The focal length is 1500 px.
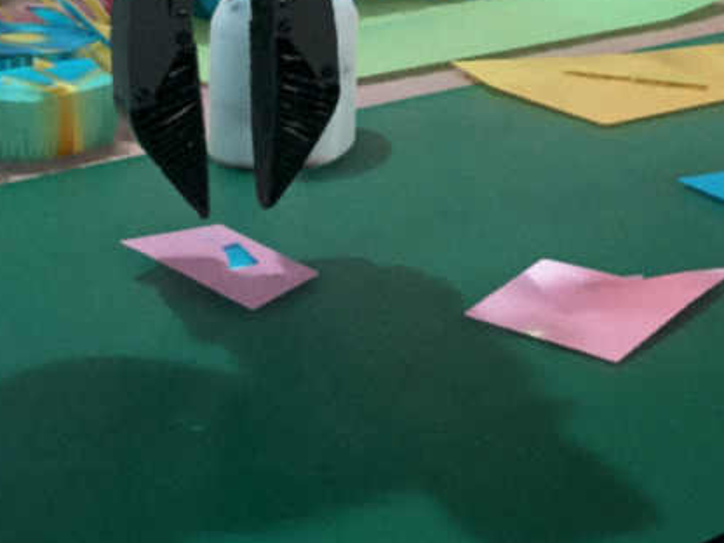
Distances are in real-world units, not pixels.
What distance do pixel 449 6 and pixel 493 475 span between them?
2.059ft

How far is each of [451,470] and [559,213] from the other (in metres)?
0.222

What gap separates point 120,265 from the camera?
58.0 centimetres

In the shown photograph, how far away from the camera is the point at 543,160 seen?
2.265 feet

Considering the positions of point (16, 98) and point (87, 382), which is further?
point (16, 98)

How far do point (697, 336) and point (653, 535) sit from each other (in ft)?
0.421

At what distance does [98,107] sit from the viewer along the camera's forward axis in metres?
0.712

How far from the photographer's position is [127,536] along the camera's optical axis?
0.396 meters

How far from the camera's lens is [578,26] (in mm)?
930

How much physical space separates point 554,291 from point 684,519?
0.147m

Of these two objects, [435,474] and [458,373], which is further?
[458,373]

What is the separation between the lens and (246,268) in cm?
56.0

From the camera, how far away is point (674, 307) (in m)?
0.517

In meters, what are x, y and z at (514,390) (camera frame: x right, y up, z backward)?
(0.048, -0.037, -0.471)

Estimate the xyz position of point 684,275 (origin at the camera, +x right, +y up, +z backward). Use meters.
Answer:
(0.117, -0.002, -0.542)

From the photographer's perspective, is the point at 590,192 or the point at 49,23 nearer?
the point at 590,192

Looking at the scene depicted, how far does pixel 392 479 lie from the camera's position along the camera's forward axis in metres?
0.421

